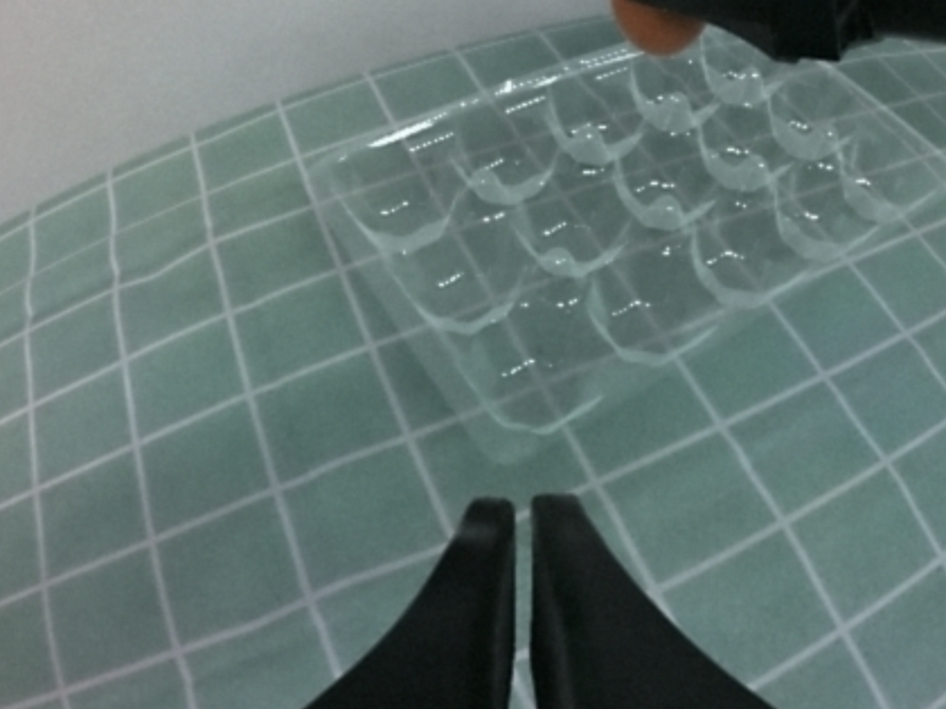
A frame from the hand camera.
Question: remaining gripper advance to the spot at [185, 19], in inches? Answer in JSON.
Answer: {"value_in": 8.6}

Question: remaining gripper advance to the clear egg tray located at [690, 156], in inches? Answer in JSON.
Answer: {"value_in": 7.6}

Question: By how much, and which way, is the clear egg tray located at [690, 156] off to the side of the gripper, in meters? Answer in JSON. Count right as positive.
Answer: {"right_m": 0.073}

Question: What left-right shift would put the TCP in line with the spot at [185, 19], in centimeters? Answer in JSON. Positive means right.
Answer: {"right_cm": -14.8}

